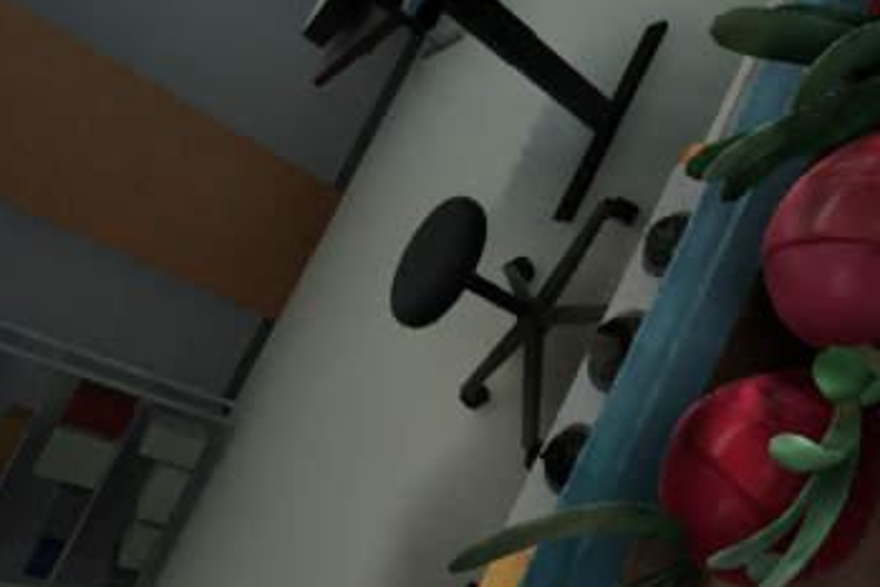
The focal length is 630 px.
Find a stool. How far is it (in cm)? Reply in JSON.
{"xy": [450, 265], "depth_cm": 117.3}
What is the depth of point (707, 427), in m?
0.148
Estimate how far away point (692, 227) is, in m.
0.186
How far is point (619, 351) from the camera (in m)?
0.394
